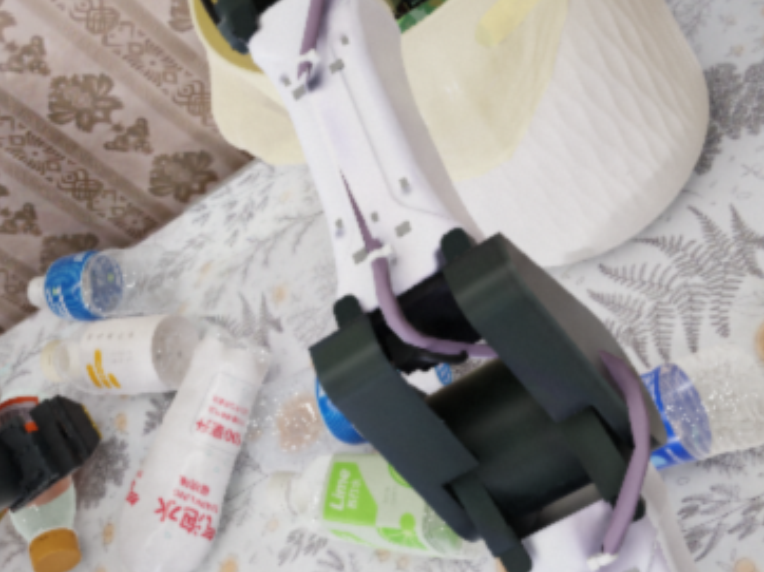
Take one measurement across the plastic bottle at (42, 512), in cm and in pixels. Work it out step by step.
Actual size ≈ 5.4 cm
Opposite edges: (11, 519), (75, 505)
Size in pixels = sqrt((75 - 11)^2 + (519 - 505)^2) = 66 px
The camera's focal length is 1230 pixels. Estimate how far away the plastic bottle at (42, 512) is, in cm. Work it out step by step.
Depth = focal length * actual size / size in pixels = 1230 * 5.4 / 66 = 100.6 cm
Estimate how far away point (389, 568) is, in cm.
84.1
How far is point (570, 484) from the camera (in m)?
0.491
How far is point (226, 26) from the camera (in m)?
0.635
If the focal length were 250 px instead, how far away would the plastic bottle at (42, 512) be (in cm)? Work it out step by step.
Depth = focal length * actual size / size in pixels = 250 * 5.4 / 66 = 20.5 cm
